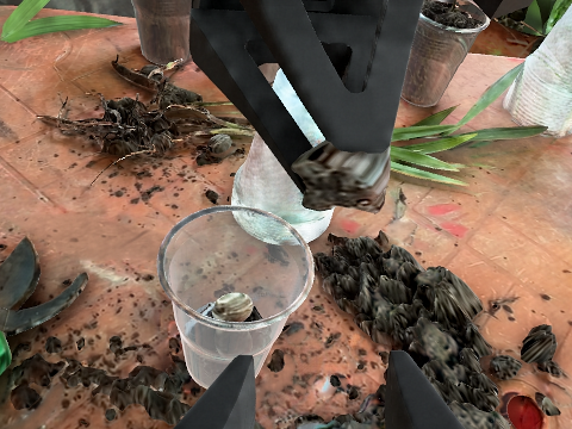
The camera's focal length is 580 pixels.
Q: Distance from camera to the small clod at x=366, y=188 minus distance to the spot at x=427, y=414: what is it?
1. 3.4 centimetres
2. 6.8 centimetres
3. 1.7 centimetres
A: 2
Q: Find the real distance, not the image one, between the small clod at x=366, y=188 and the stacked cup at x=554, y=62.
1. 23.5 centimetres
2. 44.7 centimetres
A: 2
Q: Estimate how far from the lens the stacked cup at x=554, y=62 is.
1. 270.2 centimetres
2. 89.2 centimetres
3. 51.2 centimetres
4. 155.2 centimetres
A: 3
Q: Depth to the spot at x=524, y=118, please.
1. 54.8 centimetres
2. 28.5 centimetres
A: 1
Q: From where this photo was taken, how far away is the spot at x=30, y=25?
1. 26.0 centimetres
2. 52.4 centimetres
A: 2
Q: Distance of the spot at x=502, y=130 from camera < 100 centimetres?
1. Yes
2. No
A: 1
Q: At what distance from the camera does the spot at x=287, y=53 appear?
1. 14.8 centimetres
2. 7.1 centimetres
3. 10.2 centimetres
4. 4.9 centimetres
A: 1
Q: How far off is the spot at x=459, y=10 from whoever took this picture?
1. 15.6 centimetres
2. 51.1 centimetres
3. 28.2 centimetres
4. 92.5 centimetres
A: 2
